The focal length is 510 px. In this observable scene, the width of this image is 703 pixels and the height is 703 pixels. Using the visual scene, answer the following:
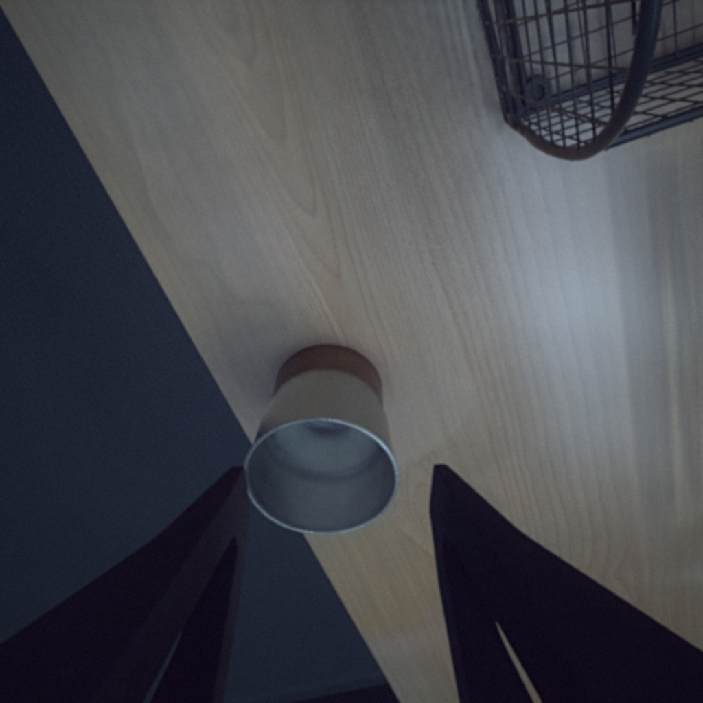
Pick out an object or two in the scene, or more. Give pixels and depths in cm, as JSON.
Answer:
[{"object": "silver steel cup", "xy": [300, 470], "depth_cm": 31.0}, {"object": "black wire basket", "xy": [541, 87], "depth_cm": 23.7}]

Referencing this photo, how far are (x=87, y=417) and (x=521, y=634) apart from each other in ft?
3.832

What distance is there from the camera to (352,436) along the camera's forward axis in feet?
1.092

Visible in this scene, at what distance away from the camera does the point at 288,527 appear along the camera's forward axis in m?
0.275

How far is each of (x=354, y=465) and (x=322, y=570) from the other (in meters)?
1.118

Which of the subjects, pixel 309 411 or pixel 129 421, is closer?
pixel 309 411

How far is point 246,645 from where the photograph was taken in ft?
4.844

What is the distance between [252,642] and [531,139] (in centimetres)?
160.8

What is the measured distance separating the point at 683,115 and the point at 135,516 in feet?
4.312

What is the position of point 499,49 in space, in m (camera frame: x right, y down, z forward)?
(0.067, -0.137, 0.232)

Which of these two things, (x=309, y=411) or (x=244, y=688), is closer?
(x=309, y=411)

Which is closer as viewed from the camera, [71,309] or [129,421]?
[71,309]

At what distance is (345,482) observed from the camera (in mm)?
306

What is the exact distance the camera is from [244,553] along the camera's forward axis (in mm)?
111

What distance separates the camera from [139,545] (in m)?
1.271

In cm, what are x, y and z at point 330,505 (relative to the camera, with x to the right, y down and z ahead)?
(-1.2, 8.8, 29.3)

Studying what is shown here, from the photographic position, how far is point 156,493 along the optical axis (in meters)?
1.183

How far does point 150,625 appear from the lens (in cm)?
6.1
